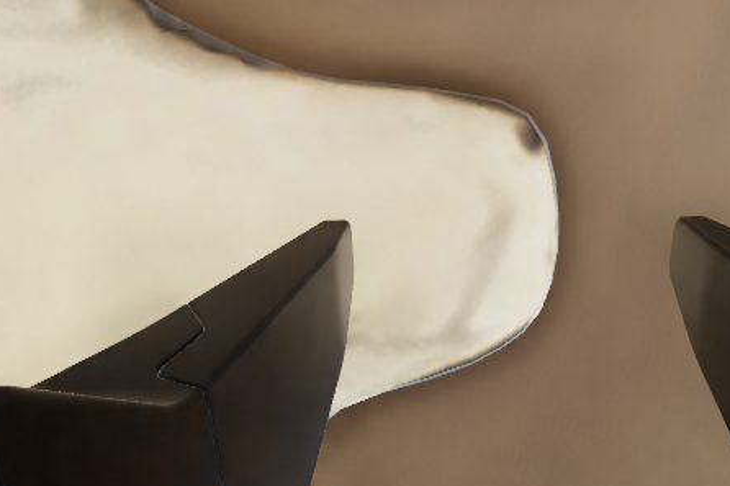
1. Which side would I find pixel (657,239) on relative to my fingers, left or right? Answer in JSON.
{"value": "right"}
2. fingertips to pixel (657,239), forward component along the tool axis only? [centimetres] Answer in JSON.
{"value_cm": 5.9}
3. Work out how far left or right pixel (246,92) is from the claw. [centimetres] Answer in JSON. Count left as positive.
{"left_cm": 5.8}
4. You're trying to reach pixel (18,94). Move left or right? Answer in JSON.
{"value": "left"}
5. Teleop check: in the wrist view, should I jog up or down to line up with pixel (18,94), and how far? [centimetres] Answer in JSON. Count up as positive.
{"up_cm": 0.7}
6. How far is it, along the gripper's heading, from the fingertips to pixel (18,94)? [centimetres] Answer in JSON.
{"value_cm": 6.3}
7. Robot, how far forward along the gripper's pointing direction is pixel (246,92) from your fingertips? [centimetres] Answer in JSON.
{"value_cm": 6.2}
